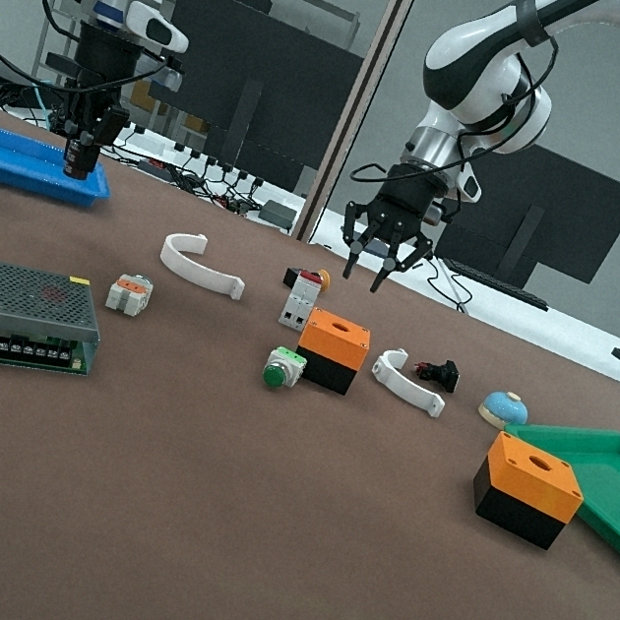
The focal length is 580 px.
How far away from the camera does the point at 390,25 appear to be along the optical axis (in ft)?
3.908

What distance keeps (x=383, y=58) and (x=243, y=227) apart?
1.504 feet

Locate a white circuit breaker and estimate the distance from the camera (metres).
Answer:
(309,284), 0.826 metres

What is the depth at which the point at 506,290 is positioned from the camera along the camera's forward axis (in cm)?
195.7

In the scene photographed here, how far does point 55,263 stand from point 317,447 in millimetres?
395

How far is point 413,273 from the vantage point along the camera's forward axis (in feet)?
5.372

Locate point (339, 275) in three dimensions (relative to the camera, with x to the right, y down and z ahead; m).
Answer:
(0.062, -0.074, 1.235)

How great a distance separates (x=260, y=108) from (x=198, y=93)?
19.4cm

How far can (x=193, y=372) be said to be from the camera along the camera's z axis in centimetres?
60.1

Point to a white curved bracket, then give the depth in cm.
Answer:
[425, 400], 75.1 cm

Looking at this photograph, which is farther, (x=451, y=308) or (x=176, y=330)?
(x=451, y=308)

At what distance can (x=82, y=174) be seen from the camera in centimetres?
78.7

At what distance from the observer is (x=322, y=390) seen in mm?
687

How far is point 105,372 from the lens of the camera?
0.535 metres

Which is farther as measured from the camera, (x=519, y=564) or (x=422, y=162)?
(x=422, y=162)

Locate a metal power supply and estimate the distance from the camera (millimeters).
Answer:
[27,337], 498 millimeters

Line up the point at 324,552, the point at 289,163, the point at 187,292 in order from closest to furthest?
the point at 324,552 → the point at 187,292 → the point at 289,163

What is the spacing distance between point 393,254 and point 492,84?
249 millimetres

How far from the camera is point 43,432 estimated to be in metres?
0.429

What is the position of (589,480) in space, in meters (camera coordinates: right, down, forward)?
(0.364, 0.222, 0.756)
